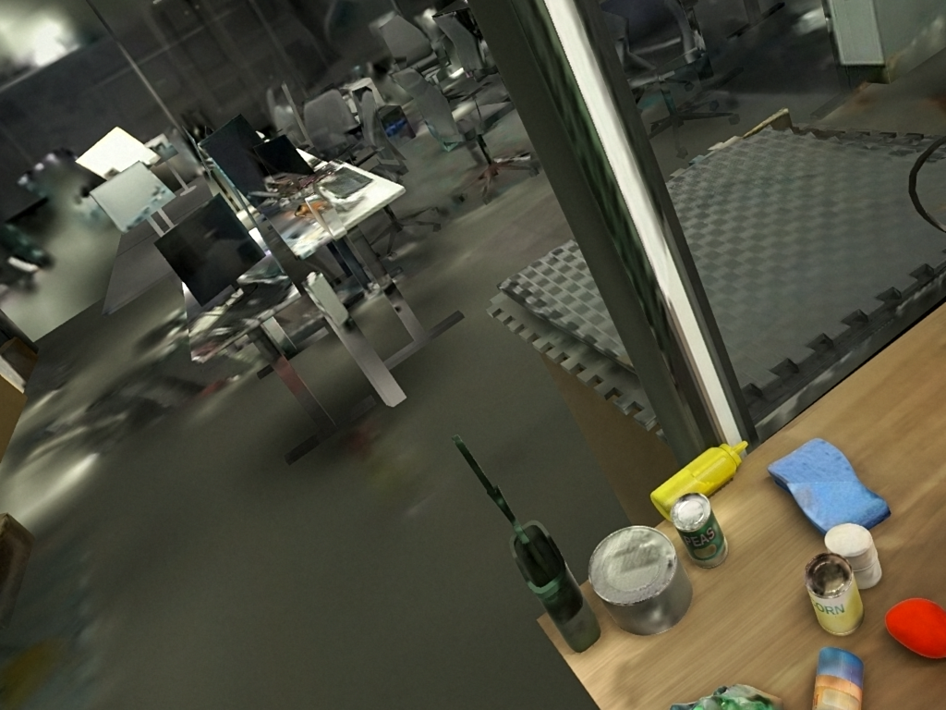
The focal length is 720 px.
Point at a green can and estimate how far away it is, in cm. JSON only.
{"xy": [704, 539], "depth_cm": 72.0}
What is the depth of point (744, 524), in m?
0.766
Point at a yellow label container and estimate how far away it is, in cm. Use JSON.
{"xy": [835, 621], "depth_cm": 62.1}
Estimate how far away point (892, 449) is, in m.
0.752
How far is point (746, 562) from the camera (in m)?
0.730
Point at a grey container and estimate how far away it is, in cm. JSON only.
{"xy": [645, 560], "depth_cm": 72.4}
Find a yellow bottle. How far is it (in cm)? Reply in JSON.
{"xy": [698, 475], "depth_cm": 80.5}
